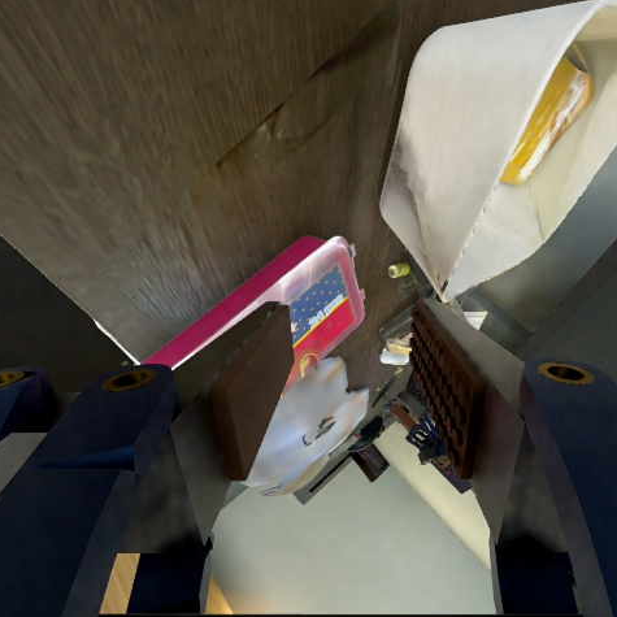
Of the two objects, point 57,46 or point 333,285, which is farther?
point 333,285

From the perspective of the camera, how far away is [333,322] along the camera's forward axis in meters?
0.240

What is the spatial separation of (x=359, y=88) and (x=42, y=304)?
1.860 feet

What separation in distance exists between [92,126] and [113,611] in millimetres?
1902

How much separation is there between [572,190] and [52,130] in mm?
346

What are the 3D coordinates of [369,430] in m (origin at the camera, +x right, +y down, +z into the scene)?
(0.155, 0.306, 0.712)

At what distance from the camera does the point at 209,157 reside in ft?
0.538

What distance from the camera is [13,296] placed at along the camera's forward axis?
1.701 feet

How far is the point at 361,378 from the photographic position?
0.493 metres

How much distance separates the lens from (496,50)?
14.4 cm

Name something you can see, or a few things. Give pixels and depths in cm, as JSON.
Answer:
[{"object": "dark cylindrical container", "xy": [372, 456], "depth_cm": 80.4}, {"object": "white plastic tub", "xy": [498, 85], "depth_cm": 14.3}]

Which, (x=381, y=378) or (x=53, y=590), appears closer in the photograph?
(x=53, y=590)

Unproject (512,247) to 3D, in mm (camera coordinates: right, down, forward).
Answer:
(196, -53, 286)

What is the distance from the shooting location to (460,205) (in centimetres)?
17.4

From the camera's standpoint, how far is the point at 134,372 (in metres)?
0.046

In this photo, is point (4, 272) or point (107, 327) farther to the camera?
point (4, 272)

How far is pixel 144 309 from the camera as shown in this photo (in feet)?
0.616

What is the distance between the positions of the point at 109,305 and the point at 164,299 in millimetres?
26
